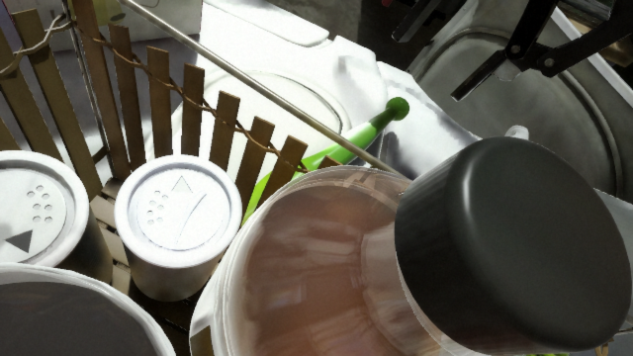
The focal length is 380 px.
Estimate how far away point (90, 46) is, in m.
0.171
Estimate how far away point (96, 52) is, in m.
0.172
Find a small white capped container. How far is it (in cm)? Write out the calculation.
Pixel: (163, 221)
Edge pixels: (119, 190), (221, 255)
Apparent size = √((221 - 119)² + (255 - 190)²) = 121 px
True size ≈ 4.0 cm
Distance = focal length · true size / apparent size = 380 · 4.0 / 121 = 12.6 cm
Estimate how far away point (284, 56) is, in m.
0.323
